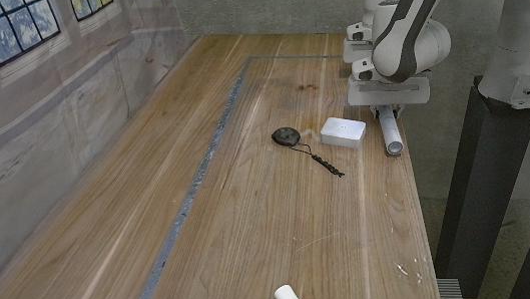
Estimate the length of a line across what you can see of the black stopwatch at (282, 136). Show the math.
Physical span ≈ 6.9 cm
Edges: (271, 136), (300, 136)
Apparent span = 300 - 271 = 29 px
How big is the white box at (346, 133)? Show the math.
Physical span ≈ 10.4 cm
Edges: (321, 129), (364, 136)
Apparent span = √((364 - 321)² + (136 - 129)²) = 44 px
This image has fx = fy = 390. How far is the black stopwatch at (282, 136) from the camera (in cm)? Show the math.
Distance from the camera = focal length × physical span / apparent span = 390 × 6.9 / 29 = 92.8 cm
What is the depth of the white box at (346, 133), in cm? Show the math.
Distance from the camera = focal length × physical span / apparent span = 390 × 10.4 / 44 = 92.2 cm
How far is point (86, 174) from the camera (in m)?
0.875
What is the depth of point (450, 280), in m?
1.190
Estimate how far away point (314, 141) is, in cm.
94.9
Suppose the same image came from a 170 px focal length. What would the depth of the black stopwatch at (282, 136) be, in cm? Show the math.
Distance from the camera = focal length × physical span / apparent span = 170 × 6.9 / 29 = 40.4 cm
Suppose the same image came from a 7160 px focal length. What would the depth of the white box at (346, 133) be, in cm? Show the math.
Distance from the camera = focal length × physical span / apparent span = 7160 × 10.4 / 44 = 1692.4 cm
